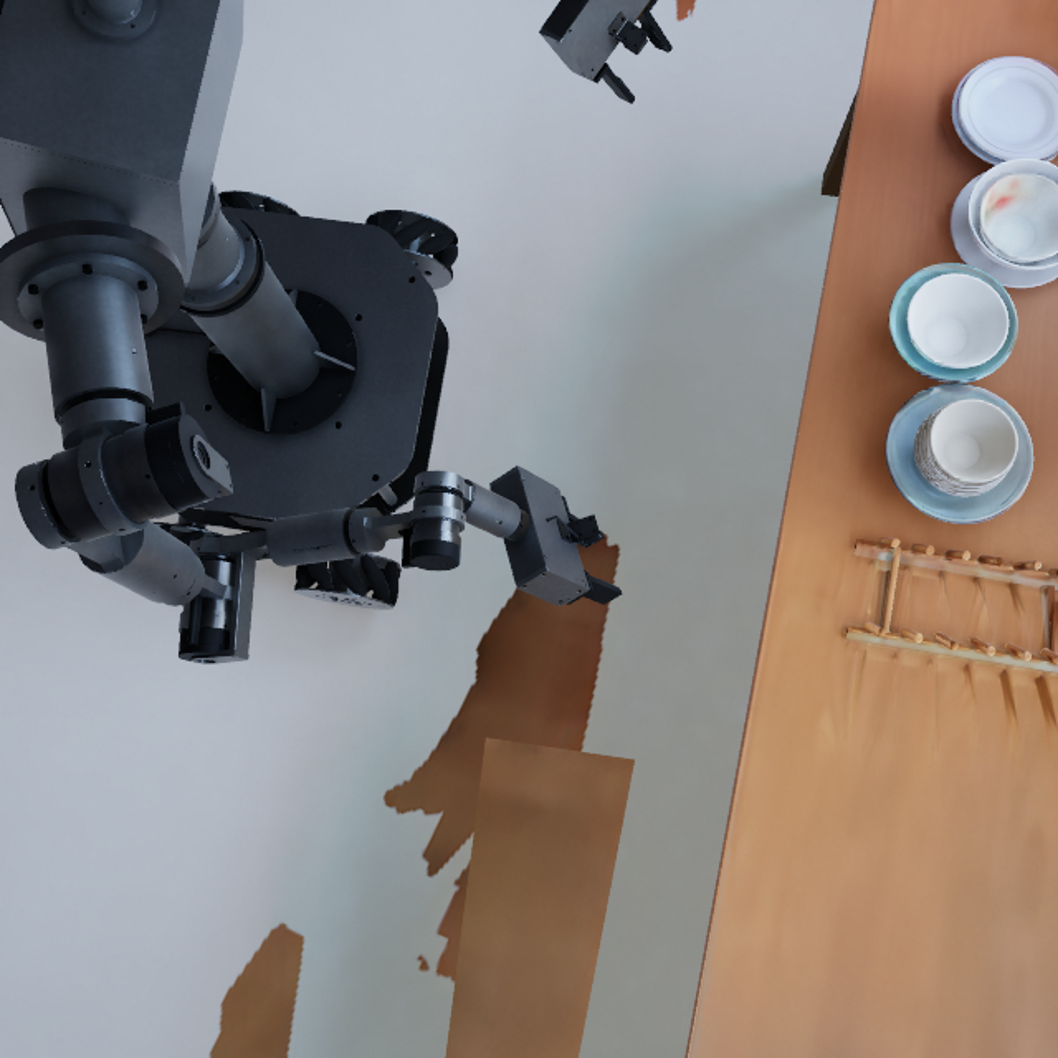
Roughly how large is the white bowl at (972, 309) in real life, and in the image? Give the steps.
Real span ≈ 11.3 cm
Opposite edges: (907, 321), (1007, 321)
Apparent span = 1007 - 907 = 100 px
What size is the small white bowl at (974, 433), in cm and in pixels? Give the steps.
Real span ≈ 9.6 cm
Opposite edges: (929, 440), (1017, 440)
Apparent span = 1017 - 929 = 88 px
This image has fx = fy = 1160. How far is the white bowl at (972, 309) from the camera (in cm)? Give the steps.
Depth = focal length × real span / apparent span = 1160 × 11.3 / 100 = 131.1 cm
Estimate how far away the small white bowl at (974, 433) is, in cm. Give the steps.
Depth = focal length × real span / apparent span = 1160 × 9.6 / 88 = 126.5 cm
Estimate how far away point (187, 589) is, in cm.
115.9
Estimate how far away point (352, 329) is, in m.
1.920
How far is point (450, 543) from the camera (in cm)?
115.2
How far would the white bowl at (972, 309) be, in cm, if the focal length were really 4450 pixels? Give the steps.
Depth = focal length × real span / apparent span = 4450 × 11.3 / 100 = 502.9 cm
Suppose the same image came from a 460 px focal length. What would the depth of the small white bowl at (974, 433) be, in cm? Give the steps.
Depth = focal length × real span / apparent span = 460 × 9.6 / 88 = 50.2 cm
